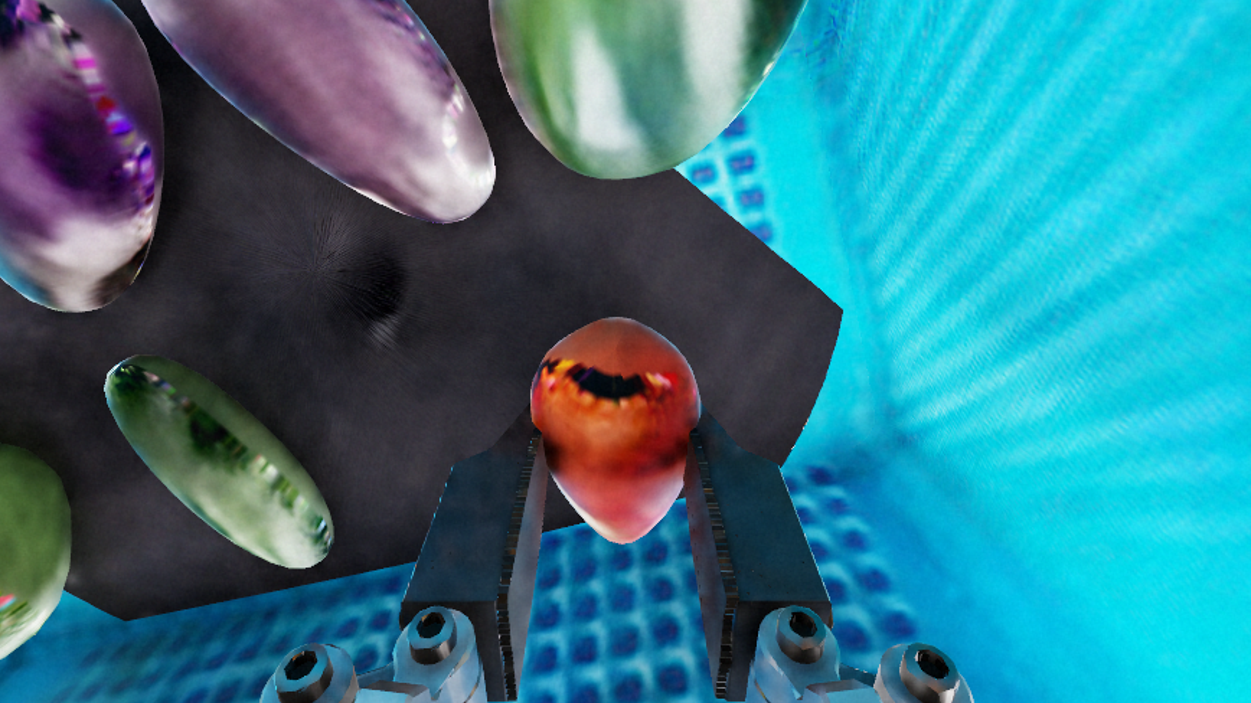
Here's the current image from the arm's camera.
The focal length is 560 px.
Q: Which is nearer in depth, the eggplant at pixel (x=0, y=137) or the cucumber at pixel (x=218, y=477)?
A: eggplant
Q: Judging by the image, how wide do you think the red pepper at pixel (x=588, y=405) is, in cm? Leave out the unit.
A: 3.4
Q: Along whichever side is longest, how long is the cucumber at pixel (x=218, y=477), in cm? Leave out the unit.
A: 8.0
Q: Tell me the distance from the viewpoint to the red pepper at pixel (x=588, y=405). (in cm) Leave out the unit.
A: 9.7
